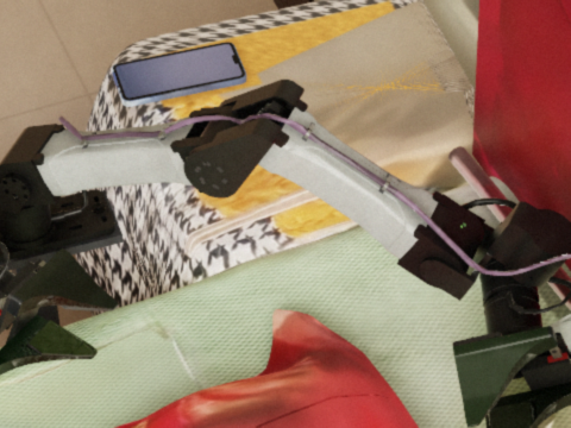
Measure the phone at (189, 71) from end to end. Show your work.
True size ≈ 16.1 cm
Edge pixels: (116, 86), (241, 61)
Size in pixels = √((241 - 116)² + (86 - 61)²) = 127 px
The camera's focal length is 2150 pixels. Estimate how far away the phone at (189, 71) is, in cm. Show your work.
Depth = focal length · true size / size in pixels = 2150 · 16.1 / 127 = 272.6 cm
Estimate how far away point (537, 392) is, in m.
2.20
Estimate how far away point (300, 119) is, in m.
2.21
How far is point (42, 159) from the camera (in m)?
2.36
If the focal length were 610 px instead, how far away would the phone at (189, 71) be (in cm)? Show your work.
Depth = focal length · true size / size in pixels = 610 · 16.1 / 127 = 77.3 cm
